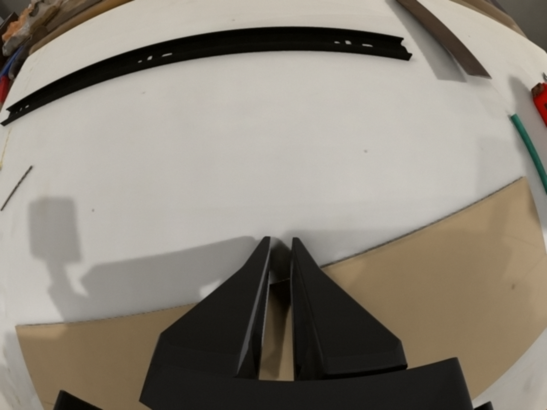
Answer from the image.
> Tell me how far into the scene the black drawer slide at (115, 67) sits, measured from the camera. Answer in metres. Digits only.
0.155
> Where along the depth axis is the green pencil at (521, 128), counting from the camera, in metres? Digits only.
0.134
> Is the surface at (442, 87) in excess of 0.1 m from the lens? (Y/N)
Y
> which is deeper the surface at (331, 103) or the surface at (261, 264)
surface at (331, 103)
> Looking at this photo, what's the depth of the surface at (264, 207), in metres? Digits only.
0.127
> What depth would a depth sensor at the camera report for the surface at (26, 297), in metres? Digits only.
0.113
> What is the distance between the camera and the surface at (535, 195), in metres? Digits only.
0.125
> What's the distance from my viewpoint to the surface at (273, 188), in metres? Digits only.
0.129
